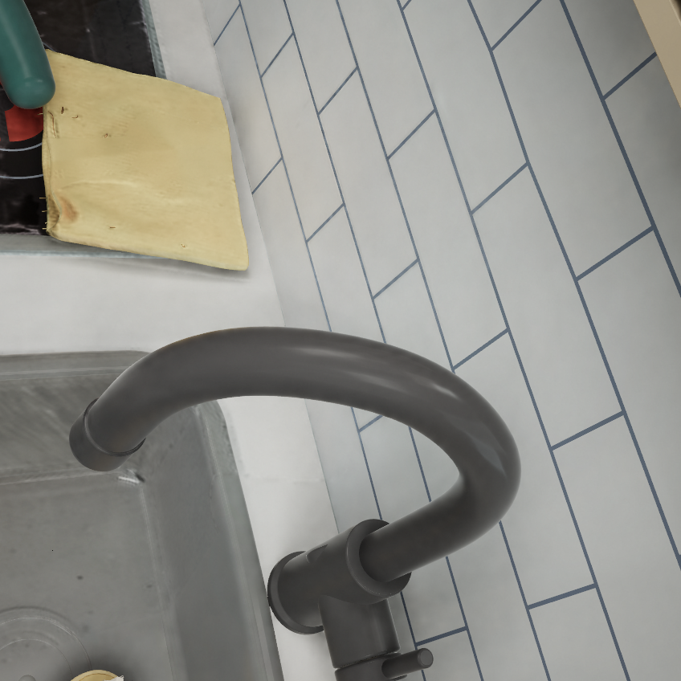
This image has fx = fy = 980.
The distance of the spot at pixel (451, 429) from the tap spout at (406, 383) is about 0.021 metres.
The distance from the camera to the green cucumber at (11, 55) exceeds that to the tap spout at (406, 383) by 0.180 metres.
Of the spot at pixel (451, 429) and the yellow cloth at (117, 148), the shallower in depth is the spot at pixel (451, 429).
The difference in camera distance, the spot at pixel (250, 540) minus the spot at pixel (506, 294), is 0.067 metres.
The spot at pixel (392, 269) appears at a camera distance of 0.430 metres.
The spot at pixel (653, 283) sits 0.314 metres from the camera.
